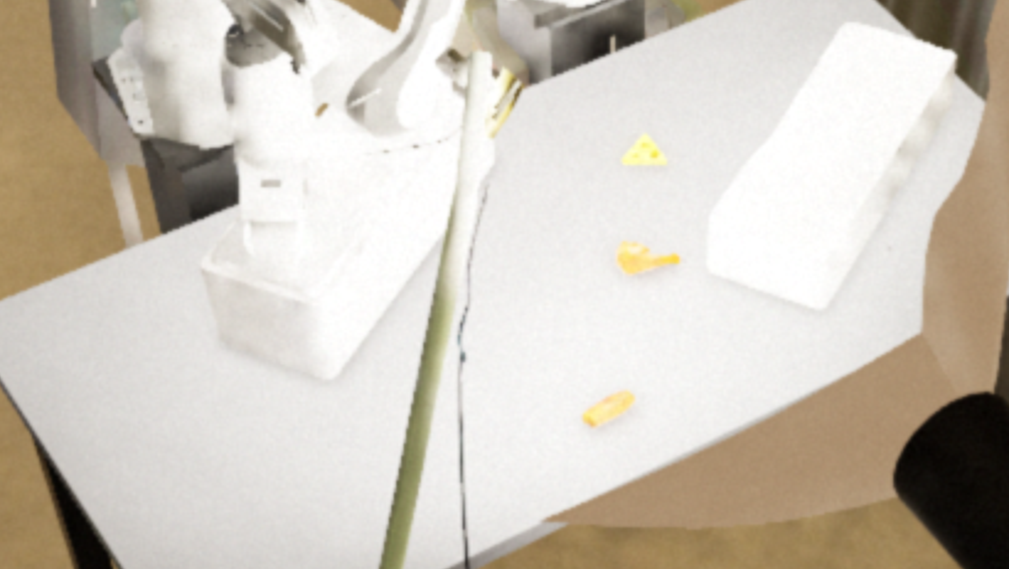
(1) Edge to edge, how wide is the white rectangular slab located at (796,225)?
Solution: 0.5 feet
